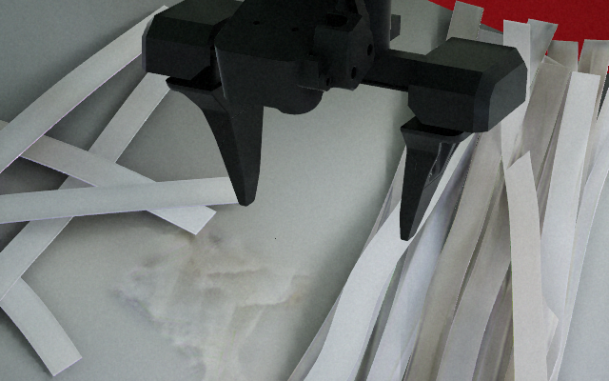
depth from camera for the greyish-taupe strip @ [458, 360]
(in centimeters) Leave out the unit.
103.1
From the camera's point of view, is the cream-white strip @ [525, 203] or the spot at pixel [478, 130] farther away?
cream-white strip @ [525, 203]
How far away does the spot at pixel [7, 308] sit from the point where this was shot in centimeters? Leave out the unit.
105.9
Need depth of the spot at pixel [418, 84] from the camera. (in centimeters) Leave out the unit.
96.1
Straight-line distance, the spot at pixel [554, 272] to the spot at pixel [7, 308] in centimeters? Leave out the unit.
28.6
